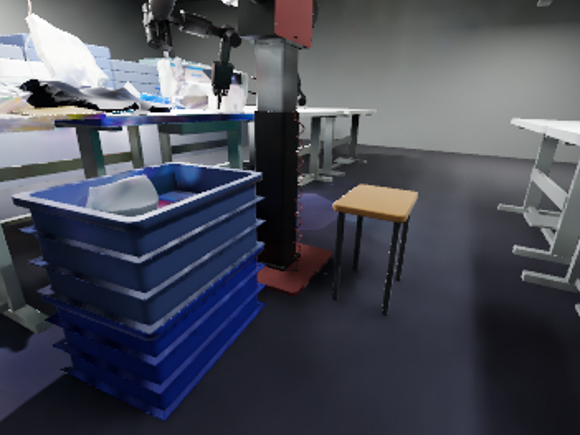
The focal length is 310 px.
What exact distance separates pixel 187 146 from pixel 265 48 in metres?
2.16

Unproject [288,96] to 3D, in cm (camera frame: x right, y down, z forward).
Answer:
(-0.7, -51.4, 132.1)

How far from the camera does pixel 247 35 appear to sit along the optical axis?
118.8 centimetres

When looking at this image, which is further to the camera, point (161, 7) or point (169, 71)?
point (169, 71)

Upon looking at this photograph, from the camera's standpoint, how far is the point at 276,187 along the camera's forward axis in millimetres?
1422

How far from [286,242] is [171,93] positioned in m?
0.95

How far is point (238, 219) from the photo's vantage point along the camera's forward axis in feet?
3.51

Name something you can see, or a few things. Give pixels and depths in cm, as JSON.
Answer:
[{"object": "blue plastic crate", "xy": [187, 240], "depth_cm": 85.3}, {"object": "stool", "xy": [399, 210], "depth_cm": 113.9}]

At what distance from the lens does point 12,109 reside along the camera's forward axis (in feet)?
3.46

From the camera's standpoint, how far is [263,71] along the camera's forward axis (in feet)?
4.24

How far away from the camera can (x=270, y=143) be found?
136.9 cm

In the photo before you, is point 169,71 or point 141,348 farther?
point 169,71

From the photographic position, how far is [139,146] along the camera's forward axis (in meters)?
2.65

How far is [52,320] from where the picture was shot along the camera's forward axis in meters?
0.95

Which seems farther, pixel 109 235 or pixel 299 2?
pixel 299 2

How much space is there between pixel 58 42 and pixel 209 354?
1.79 metres

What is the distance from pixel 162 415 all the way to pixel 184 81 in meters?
1.45

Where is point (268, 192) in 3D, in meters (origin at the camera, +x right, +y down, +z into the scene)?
(-0.100, -0.116, 1.452)
